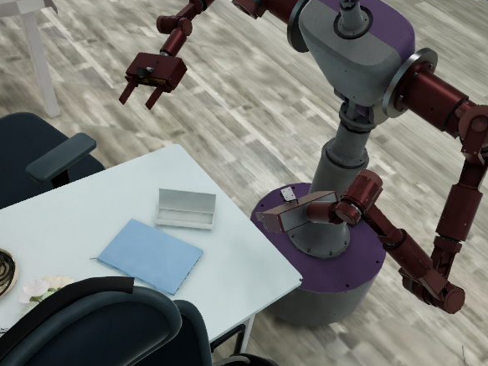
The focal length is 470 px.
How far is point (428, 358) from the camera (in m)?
1.947
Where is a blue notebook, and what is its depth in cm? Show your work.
Position in the image: (166, 259)
Opposite edges: (112, 239), (189, 273)
Apparent size = √((189 - 112)² + (273 - 239)²) = 84 px
Physical size ≈ 21.3 cm
Depth = focal length · physical size / apparent size = 470 · 21.3 / 84 = 119.2 cm
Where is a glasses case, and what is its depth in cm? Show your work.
Position in the image: (199, 206)
Opposite edges: (158, 205), (215, 211)
Apparent size = √((215 - 158)² + (211 - 205)²) = 57 px
Physical size ≈ 15.2 cm
Depth = focal length · physical size / apparent size = 470 · 15.2 / 57 = 125.3 cm
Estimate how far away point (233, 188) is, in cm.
237.7
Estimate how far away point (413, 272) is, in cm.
100.5
